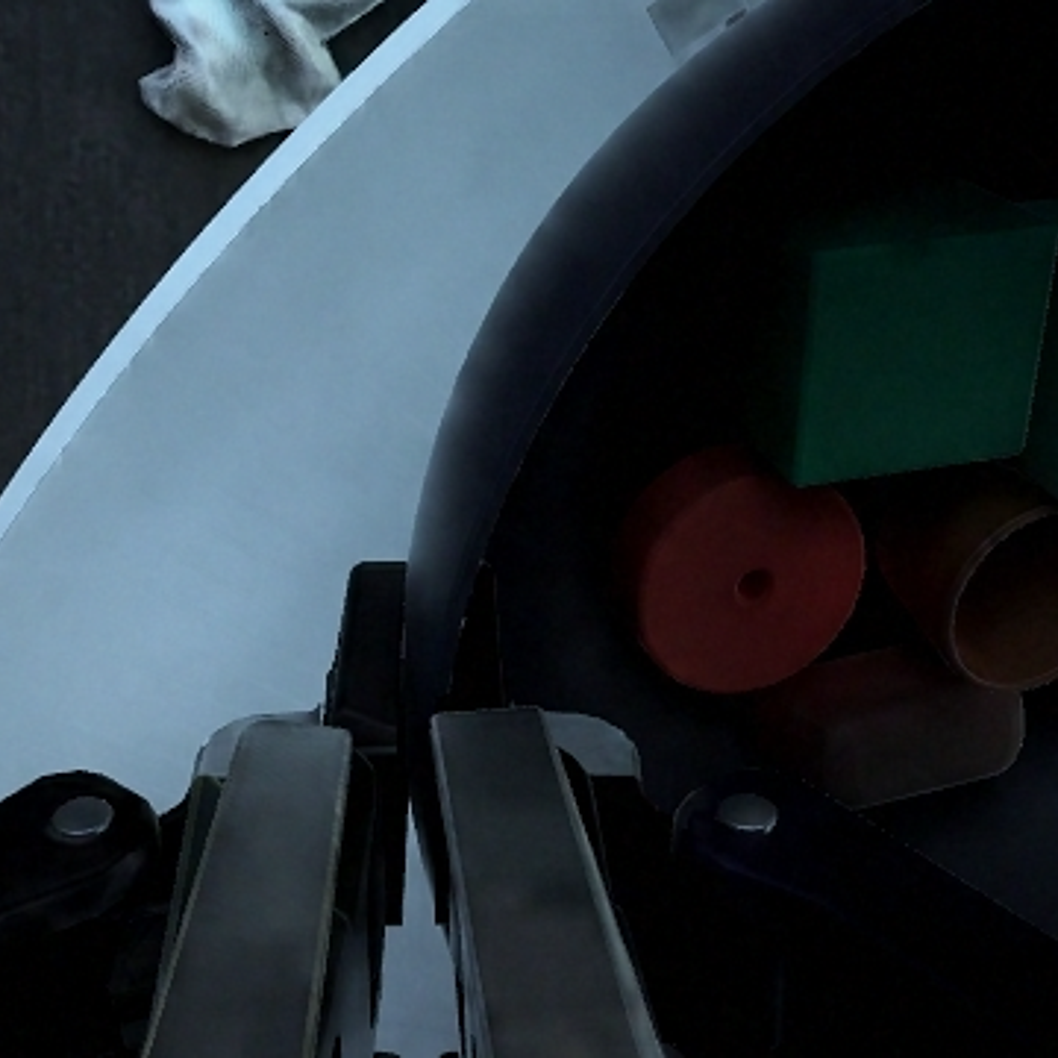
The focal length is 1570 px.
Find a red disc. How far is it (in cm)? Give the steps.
Pixel: (777, 551)
Edge pixels: (651, 482), (821, 652)
Apparent span = sqrt((821 - 651)**2 + (652 - 482)**2) = 240 px
Physical span ~ 3.6 cm
Depth = focal length * physical span / apparent span = 1570 * 3.6 / 240 = 23.6 cm
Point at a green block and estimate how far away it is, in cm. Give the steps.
Pixel: (938, 283)
Edge pixels: (723, 346), (1045, 314)
Apparent span = sqrt((1045 - 723)**2 + (346 - 314)**2) = 324 px
Physical span ~ 4.0 cm
Depth = focal length * physical span / apparent span = 1570 * 4.0 / 324 = 19.4 cm
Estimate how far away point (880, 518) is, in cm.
23.5
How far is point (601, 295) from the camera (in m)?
0.135
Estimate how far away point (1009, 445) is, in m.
0.204
